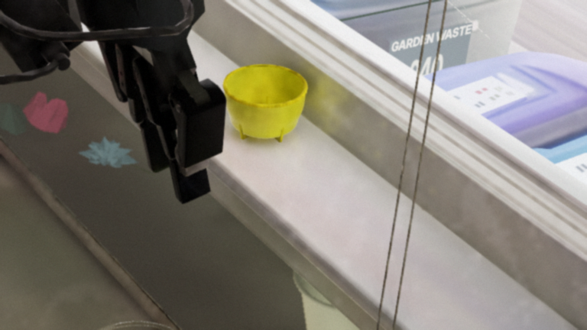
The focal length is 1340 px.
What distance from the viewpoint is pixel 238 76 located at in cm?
95.2

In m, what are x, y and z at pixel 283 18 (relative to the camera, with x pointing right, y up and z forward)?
(-0.008, 0.107, 0.979)

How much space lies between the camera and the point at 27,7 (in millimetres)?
704

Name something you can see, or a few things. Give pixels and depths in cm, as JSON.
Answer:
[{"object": "yellow cup", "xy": [270, 115], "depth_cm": 91.4}]

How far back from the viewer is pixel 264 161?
91.6cm

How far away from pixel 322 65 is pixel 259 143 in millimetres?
70

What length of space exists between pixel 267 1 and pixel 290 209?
0.661 feet

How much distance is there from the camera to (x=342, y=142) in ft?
3.069

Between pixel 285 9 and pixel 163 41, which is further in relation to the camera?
pixel 285 9

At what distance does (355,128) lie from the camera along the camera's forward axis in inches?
36.08

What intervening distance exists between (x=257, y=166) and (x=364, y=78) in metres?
0.094

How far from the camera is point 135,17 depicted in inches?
30.02

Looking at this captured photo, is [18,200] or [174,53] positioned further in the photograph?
[18,200]

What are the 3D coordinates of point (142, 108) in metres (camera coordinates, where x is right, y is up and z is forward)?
(-0.097, 0.037, 0.862)

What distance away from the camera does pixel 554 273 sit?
78.4 centimetres

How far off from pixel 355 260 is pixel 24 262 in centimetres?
54.0

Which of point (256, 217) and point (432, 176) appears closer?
point (432, 176)

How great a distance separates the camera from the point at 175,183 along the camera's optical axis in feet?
2.786
